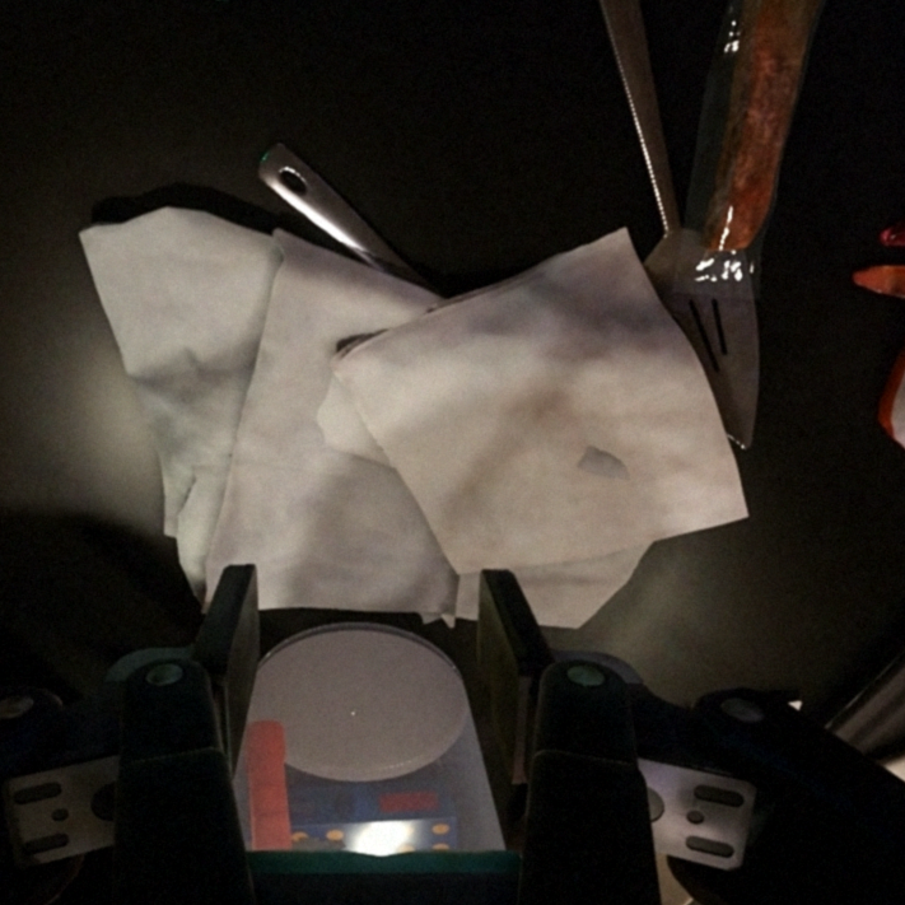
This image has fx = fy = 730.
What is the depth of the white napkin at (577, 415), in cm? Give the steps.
Physical size ≈ 16.2 cm
Edges: (404, 485), (701, 365)
Size in pixels = √((701 - 404)² + (485 - 365)²) = 320 px
Distance from the camera = focal length · physical size / size in pixels = 730 · 16.2 / 320 = 37.0 cm
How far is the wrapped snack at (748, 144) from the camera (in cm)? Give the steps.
Physical size ≈ 3.8 cm
Edges: (697, 133), (783, 152)
Size in pixels = √((783 - 697)² + (152 - 133)²) = 88 px
Distance from the camera = focal length · physical size / size in pixels = 730 · 3.8 / 88 = 31.5 cm
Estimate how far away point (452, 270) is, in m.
0.37
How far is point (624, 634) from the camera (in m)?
0.51
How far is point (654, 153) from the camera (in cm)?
33.9
